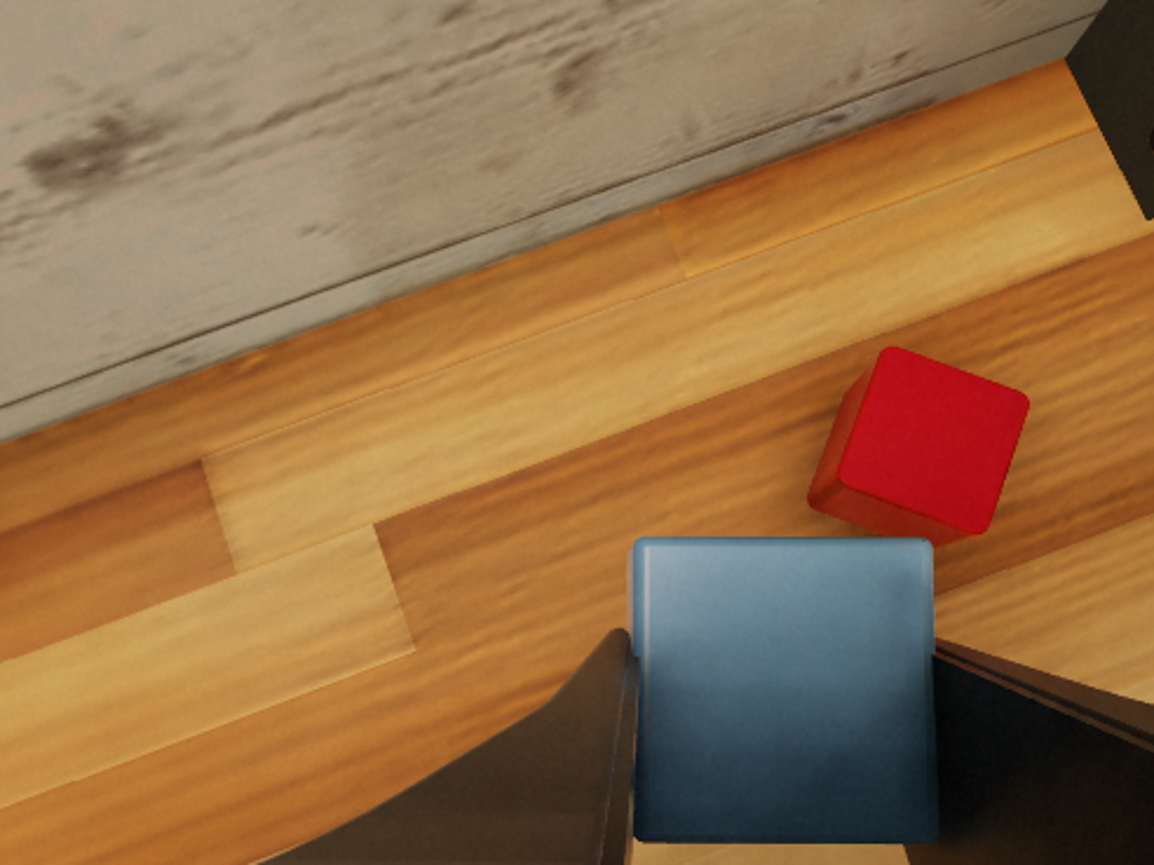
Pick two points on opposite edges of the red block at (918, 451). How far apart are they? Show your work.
Actual size: about 3.6 cm
Opposite edges: (835, 421), (1003, 482)
Apparent size = sqrt((1003 - 835)^2 + (482 - 421)^2) = 179 px
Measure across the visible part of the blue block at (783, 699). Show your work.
Actual size: about 2.9 cm
Opposite edges: (783, 537), (783, 843)
Apparent size = 843 - 537 = 306 px
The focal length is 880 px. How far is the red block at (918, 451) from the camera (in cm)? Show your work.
Depth = focal length * actual size / apparent size = 880 * 3.6 / 179 = 17.7 cm
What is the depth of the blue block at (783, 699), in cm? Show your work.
Depth = focal length * actual size / apparent size = 880 * 2.9 / 306 = 8.3 cm
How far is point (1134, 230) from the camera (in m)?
0.201
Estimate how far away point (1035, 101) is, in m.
0.207
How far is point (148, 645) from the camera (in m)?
0.192
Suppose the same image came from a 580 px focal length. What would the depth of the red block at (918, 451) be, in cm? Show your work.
Depth = focal length * actual size / apparent size = 580 * 3.6 / 179 = 11.7 cm
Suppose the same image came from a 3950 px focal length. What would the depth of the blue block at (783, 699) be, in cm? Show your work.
Depth = focal length * actual size / apparent size = 3950 * 2.9 / 306 = 37.4 cm
